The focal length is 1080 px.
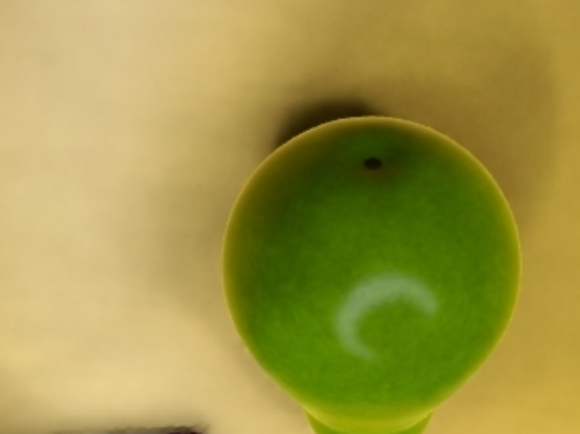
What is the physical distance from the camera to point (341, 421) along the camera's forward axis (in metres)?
0.244

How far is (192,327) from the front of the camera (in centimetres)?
29.2

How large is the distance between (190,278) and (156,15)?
7.0 cm

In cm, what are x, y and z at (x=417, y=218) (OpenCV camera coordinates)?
(2.5, 0.0, 21.3)

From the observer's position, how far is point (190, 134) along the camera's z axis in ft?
0.885

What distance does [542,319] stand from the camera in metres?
0.285

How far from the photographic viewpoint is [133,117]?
10.59 inches

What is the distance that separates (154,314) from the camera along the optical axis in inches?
11.45

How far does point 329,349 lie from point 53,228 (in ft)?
0.323

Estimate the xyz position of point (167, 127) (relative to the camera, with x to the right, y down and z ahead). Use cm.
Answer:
(-3.0, -2.2, 26.9)

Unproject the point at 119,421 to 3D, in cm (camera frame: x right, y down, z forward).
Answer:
(-4.7, 5.7, 30.5)

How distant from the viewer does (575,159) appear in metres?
0.267

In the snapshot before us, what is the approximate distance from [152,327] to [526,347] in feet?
0.331

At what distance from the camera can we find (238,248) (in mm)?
227

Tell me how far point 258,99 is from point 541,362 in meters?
0.105

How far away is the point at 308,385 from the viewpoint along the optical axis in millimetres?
226
